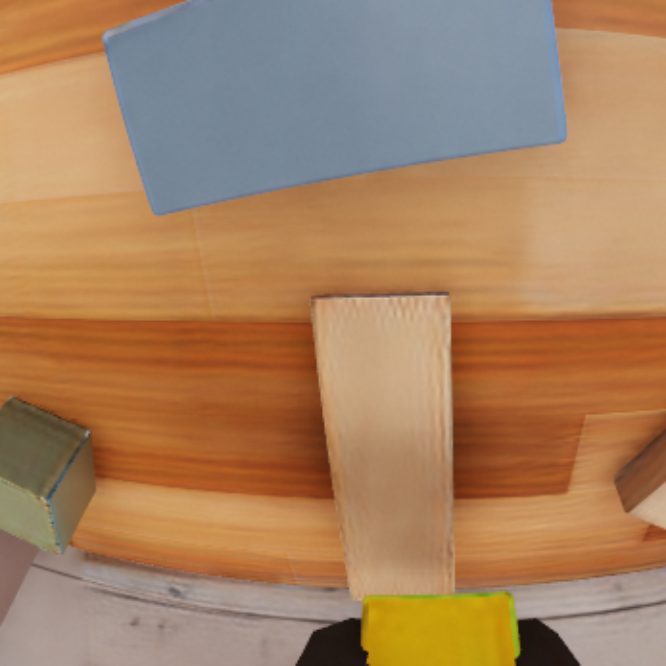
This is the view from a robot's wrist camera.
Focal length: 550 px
**Question:** How much lateral travel brings the tool tip in line with the green cube located at (10, 484)? Say it as you would aloud.
**Answer:** Eleven centimetres left

**Question:** What direction, left or right, puts the gripper in line with the plain wood block located at (384, 496)?
**Answer:** Left

**Question:** Up or down, in the image from the gripper's camera, to point the fingers at the green cube located at (10, 484)?
**Answer:** Up

